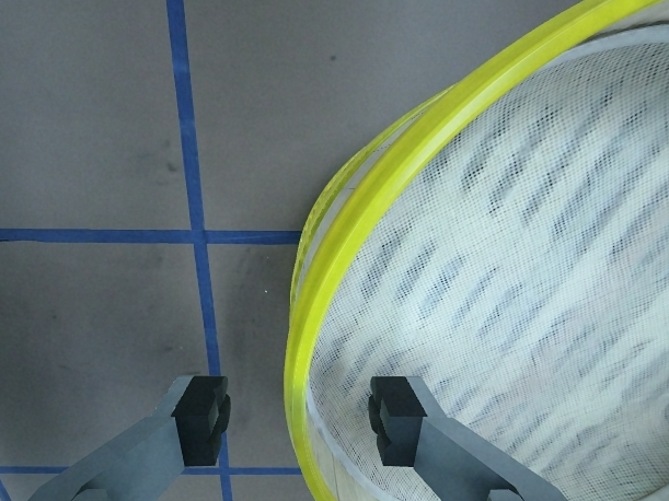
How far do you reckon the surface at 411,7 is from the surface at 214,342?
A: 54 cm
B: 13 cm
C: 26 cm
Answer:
C
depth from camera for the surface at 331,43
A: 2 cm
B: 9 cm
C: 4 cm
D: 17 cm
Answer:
D
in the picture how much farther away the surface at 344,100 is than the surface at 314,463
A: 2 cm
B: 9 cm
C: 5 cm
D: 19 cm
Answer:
B
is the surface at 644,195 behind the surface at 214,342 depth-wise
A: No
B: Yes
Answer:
A
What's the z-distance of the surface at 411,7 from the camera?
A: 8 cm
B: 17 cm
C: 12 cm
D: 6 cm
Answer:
B
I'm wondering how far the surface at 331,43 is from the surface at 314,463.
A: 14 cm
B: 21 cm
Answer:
B
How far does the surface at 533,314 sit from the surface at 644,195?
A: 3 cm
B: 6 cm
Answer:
B
